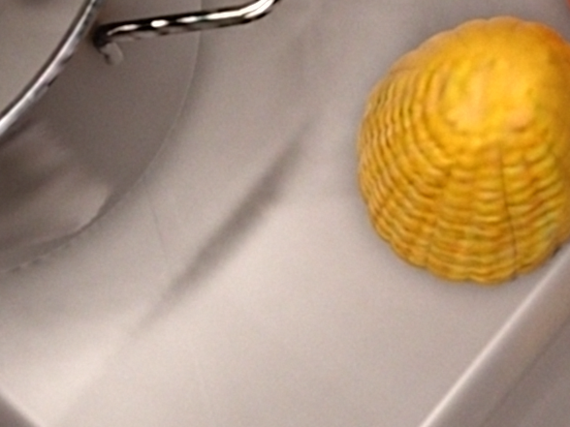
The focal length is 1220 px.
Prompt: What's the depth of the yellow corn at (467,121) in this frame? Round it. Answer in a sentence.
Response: The distance between the lens and the yellow corn at (467,121) is 0.16 metres.

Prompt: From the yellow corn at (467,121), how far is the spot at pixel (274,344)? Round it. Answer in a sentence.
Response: The estimated distance from the spot at pixel (274,344) to the yellow corn at (467,121) is 0.05 metres.

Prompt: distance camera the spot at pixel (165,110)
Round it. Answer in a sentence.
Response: Measured from the camera, the spot at pixel (165,110) is 0.18 metres away.

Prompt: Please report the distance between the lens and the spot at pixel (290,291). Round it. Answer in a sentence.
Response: From the viewpoint of this photo, the spot at pixel (290,291) is 0.19 metres away.

